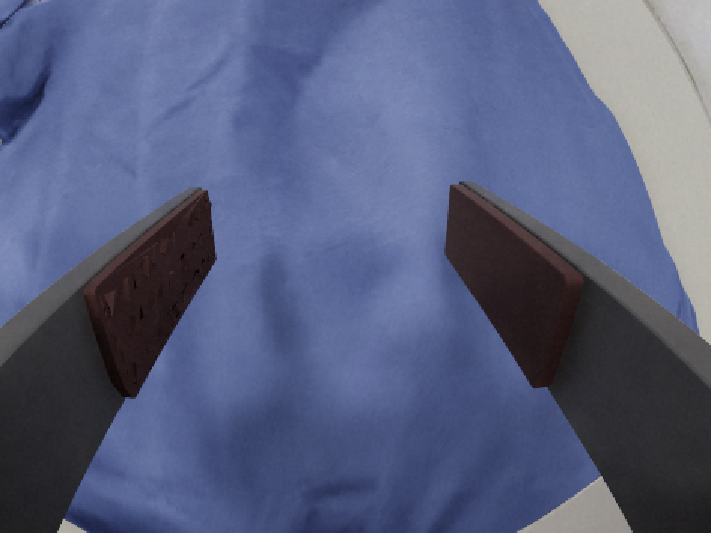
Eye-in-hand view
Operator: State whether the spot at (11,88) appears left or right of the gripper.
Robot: Looks like left.
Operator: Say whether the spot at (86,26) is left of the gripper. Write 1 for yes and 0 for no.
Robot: 1
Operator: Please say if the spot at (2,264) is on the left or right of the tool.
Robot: Left, no doubt.
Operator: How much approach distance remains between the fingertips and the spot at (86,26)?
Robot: That'd be 8.6 cm.
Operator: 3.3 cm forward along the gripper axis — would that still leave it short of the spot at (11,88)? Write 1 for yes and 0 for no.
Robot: 1
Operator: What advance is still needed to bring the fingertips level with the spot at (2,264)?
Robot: Around 4.0 cm forward.
